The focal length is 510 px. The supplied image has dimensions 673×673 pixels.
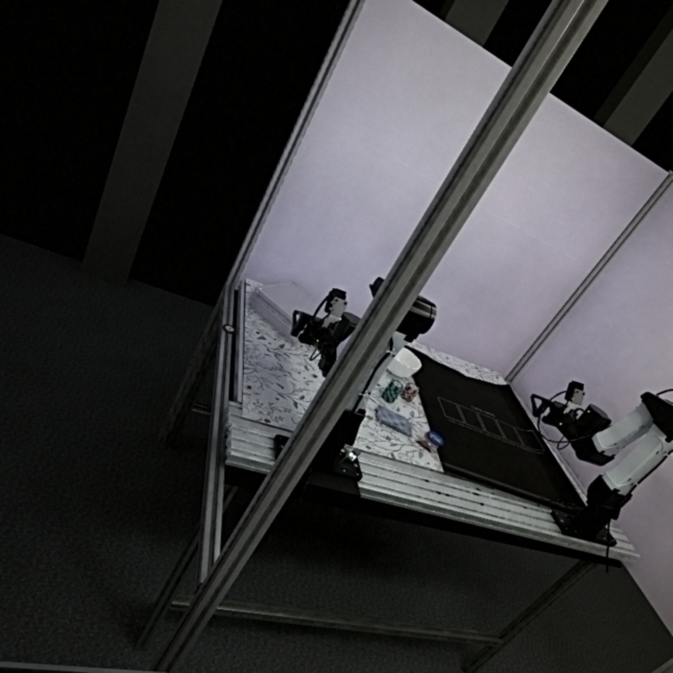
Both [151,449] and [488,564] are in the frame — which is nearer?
[151,449]

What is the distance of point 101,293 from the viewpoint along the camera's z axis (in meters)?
2.565

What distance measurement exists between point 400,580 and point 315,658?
0.516 metres

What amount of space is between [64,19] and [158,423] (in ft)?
5.663

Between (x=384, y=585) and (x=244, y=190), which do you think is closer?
(x=384, y=585)

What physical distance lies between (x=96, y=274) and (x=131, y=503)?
1.399 m

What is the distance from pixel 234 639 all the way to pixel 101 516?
0.554m

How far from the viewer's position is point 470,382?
1.855 meters

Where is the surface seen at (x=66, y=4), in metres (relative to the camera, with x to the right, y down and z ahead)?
(-1.115, -1.368, 2.121)

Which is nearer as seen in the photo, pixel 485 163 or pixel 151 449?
pixel 485 163

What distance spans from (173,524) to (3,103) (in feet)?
6.496

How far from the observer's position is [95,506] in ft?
5.348

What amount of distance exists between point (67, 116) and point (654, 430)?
2.589 metres

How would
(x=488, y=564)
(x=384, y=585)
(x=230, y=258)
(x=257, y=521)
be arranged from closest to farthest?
(x=257, y=521), (x=384, y=585), (x=488, y=564), (x=230, y=258)

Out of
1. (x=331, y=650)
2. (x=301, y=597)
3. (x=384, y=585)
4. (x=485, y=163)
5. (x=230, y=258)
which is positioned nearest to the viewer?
(x=485, y=163)

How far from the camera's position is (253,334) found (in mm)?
1418

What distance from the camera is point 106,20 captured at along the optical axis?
7.123ft

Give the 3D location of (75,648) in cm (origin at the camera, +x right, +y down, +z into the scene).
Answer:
(-65.6, 78.6, 129.3)

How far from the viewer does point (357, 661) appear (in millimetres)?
1626

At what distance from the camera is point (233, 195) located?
265.5cm

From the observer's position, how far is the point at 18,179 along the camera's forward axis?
245.1cm

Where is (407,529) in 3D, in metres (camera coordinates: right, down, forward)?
(0.310, 0.839, 2.232)

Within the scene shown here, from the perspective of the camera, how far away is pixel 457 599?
2.039m
